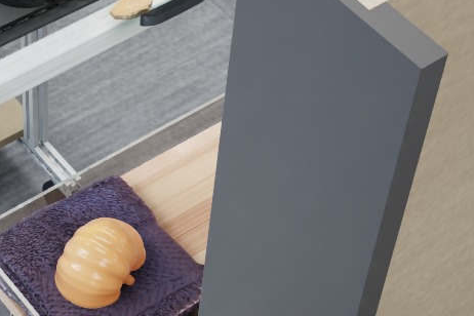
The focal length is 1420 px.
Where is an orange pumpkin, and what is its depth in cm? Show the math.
Position in the image: (91, 255)
Endpoints: (77, 305), (122, 221)
Apparent size = sqrt((122 - 77)^2 + (305 - 221)^2) = 95 px
Physical size ≈ 5.8 cm
Depth = focal length * physical size / apparent size = 1420 * 5.8 / 95 = 86.7 cm
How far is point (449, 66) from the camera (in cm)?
51.2
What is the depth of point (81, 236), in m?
0.849
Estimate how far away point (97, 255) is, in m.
0.838
